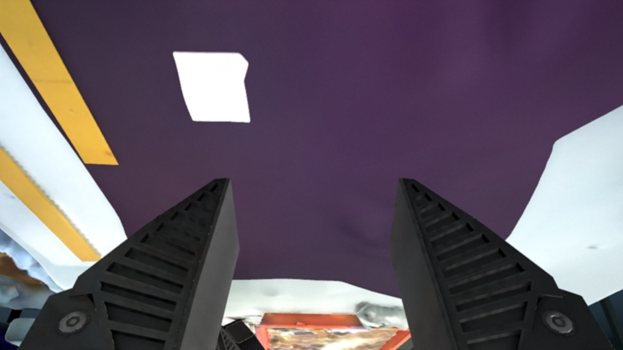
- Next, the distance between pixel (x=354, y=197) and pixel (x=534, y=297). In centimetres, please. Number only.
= 27.9
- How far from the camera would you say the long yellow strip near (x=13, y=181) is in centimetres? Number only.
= 34.2
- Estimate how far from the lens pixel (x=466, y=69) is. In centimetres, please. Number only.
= 24.1
